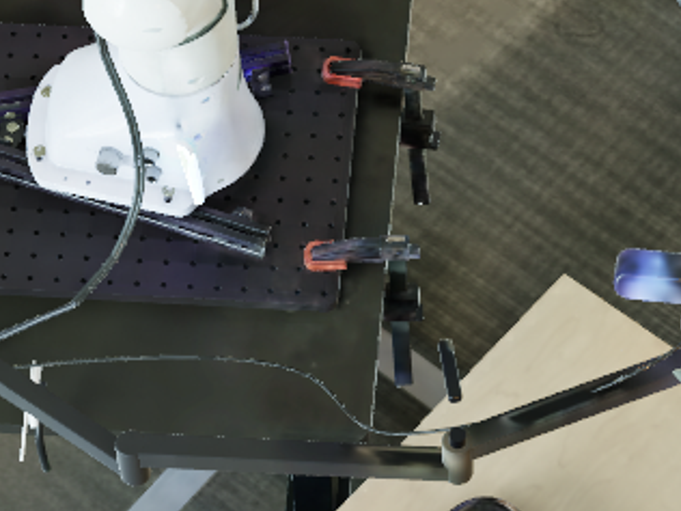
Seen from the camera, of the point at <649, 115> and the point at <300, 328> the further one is the point at <649, 115>.
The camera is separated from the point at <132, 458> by 3.23 meters.
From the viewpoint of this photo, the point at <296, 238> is 3.71 meters away.
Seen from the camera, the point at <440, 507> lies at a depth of 3.55 meters.
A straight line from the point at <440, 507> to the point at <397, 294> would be 0.27 meters long.
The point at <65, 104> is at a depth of 3.67 meters.
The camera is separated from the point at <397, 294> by 3.73 meters.
